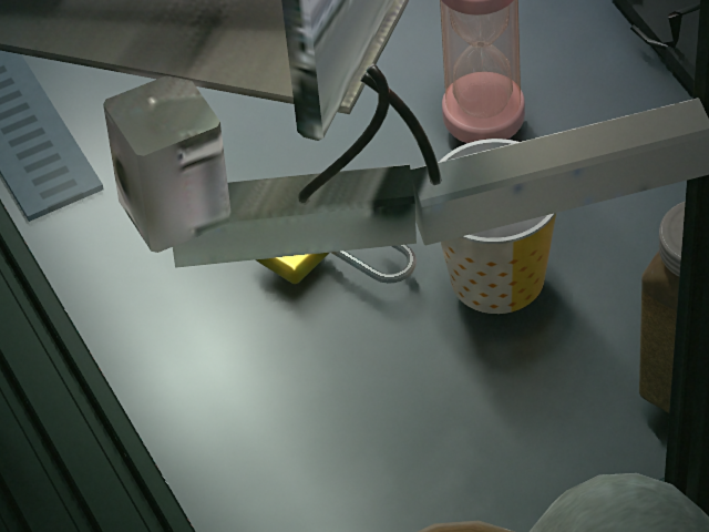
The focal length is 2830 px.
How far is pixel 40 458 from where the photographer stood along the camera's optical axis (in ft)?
4.618

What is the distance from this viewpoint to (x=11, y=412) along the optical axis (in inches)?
55.72

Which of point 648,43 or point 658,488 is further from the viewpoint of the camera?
point 648,43

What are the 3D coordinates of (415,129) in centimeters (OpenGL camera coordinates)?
(2.2, 5.0, -102.9)

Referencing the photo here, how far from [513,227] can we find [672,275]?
158mm

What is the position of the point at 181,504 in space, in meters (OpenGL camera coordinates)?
(-0.085, -0.117, -1.380)

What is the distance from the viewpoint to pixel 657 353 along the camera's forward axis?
1349 mm

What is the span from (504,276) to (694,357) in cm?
18.3

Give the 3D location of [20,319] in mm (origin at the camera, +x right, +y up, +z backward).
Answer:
(-172, -28, -1453)

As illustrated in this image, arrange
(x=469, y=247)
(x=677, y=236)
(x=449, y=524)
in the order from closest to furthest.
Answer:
(x=449, y=524) → (x=677, y=236) → (x=469, y=247)

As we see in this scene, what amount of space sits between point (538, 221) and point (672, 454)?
7.29 inches

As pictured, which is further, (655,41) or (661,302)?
(655,41)

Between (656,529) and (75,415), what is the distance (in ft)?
1.127

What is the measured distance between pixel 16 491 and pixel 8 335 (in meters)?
0.098

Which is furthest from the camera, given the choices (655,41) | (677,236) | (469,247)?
(655,41)

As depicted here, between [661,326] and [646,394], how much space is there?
60 mm

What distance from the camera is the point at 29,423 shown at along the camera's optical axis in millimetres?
1422

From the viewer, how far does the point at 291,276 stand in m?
1.442

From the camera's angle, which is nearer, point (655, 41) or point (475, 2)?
point (475, 2)

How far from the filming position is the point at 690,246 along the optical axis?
1172mm

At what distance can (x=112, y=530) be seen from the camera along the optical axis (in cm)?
136.7

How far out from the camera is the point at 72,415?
141.2 cm

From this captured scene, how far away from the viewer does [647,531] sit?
1.198 meters
